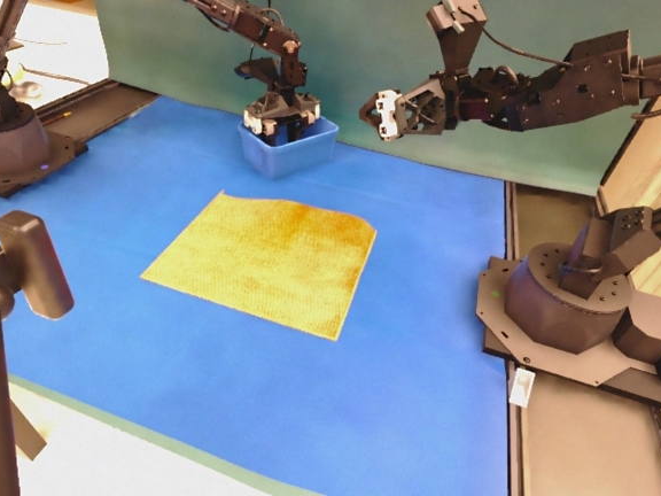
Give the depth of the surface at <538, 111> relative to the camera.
about 43.6 cm
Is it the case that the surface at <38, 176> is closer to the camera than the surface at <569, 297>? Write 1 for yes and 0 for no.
0
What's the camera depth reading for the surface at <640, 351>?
about 51.7 cm
